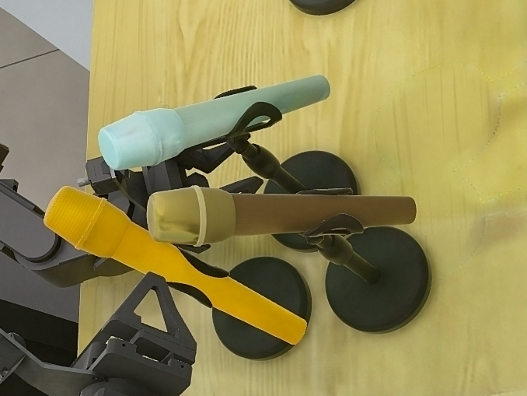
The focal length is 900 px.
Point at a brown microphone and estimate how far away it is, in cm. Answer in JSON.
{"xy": [211, 218], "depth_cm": 66.3}
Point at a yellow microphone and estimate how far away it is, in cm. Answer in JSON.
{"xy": [116, 231], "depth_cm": 72.0}
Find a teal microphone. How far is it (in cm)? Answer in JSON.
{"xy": [177, 127], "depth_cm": 71.7}
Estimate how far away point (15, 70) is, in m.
2.18
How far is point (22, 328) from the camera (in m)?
1.35
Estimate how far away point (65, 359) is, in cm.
150.0
